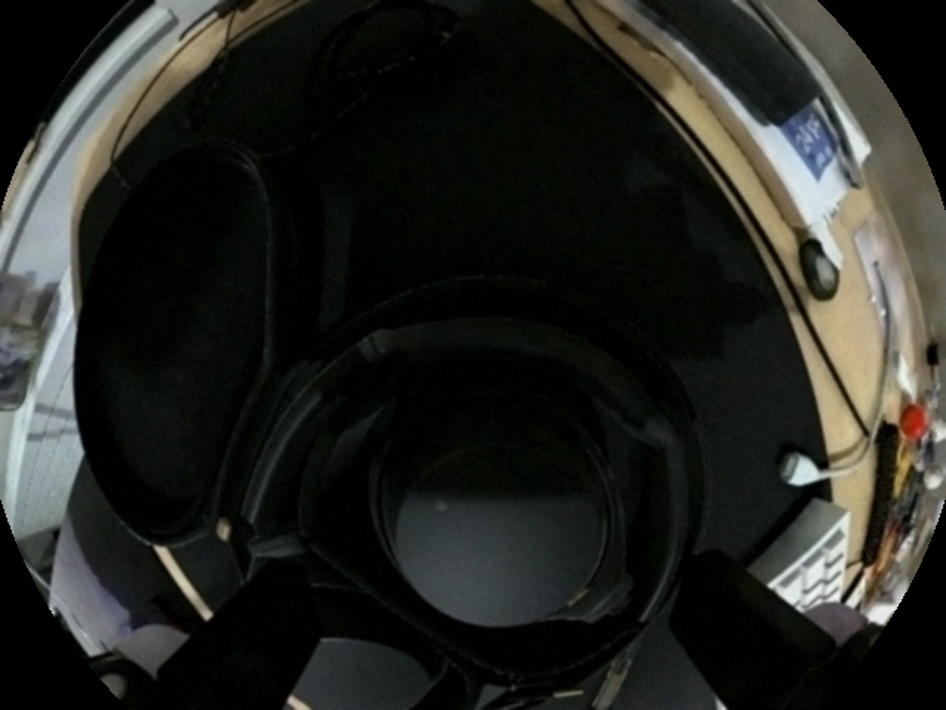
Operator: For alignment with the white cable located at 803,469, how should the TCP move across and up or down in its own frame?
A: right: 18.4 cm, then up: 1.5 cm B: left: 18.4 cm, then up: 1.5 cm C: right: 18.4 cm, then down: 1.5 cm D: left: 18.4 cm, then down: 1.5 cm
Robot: C
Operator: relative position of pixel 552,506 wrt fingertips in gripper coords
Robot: right: 1.5 cm, then up: 1.2 cm, then forward: 2.0 cm
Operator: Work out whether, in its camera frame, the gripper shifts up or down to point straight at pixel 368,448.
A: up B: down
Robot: A
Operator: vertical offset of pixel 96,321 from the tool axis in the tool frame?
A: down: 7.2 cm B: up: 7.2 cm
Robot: B
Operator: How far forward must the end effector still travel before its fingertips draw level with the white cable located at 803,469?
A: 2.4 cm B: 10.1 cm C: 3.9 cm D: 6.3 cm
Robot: D
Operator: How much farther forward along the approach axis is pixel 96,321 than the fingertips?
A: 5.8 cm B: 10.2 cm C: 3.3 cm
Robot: A
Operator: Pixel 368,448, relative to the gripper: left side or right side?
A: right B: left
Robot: B
